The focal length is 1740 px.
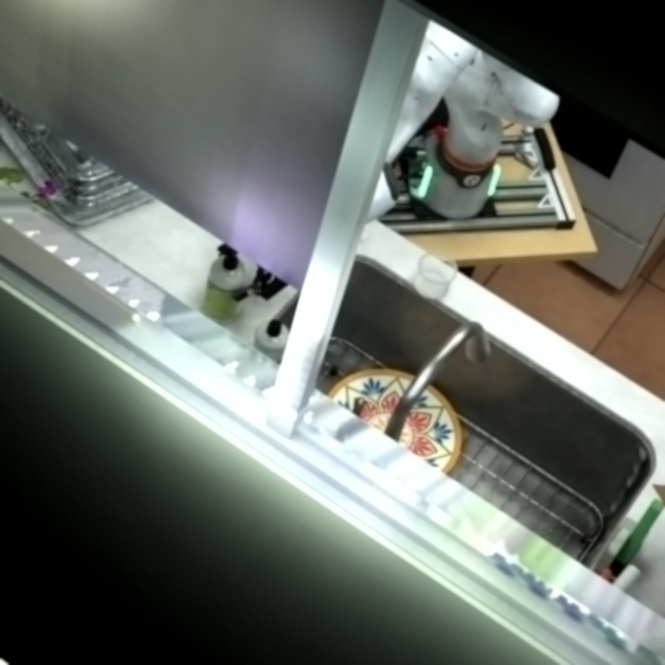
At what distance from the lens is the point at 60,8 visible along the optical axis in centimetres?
232.7

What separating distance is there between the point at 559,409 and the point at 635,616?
77.0 centimetres

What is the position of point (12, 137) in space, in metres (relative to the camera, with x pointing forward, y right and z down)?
(3.275, -0.602, -0.368)

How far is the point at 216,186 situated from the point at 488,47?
633mm

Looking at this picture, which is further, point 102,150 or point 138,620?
point 138,620

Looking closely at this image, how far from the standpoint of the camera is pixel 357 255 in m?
3.28

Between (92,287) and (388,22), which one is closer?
(388,22)

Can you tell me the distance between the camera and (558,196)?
146.15 inches

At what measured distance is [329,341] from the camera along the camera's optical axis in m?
3.46

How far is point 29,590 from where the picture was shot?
10.940ft

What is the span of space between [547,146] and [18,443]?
4.536 ft

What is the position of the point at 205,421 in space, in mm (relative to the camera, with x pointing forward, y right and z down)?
(2596, -189, 132)

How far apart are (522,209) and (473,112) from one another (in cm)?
33.8

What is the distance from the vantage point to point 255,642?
294.5 centimetres

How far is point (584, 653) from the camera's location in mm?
2471

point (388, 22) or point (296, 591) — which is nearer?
point (388, 22)

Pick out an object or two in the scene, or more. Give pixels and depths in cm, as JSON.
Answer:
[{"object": "clear plastic cup", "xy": [433, 269], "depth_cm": 327.8}, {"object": "soap pump bottle", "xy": [219, 276], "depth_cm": 303.2}, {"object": "sink grid rack", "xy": [586, 538], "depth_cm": 327.9}]

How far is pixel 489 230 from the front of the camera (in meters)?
3.63
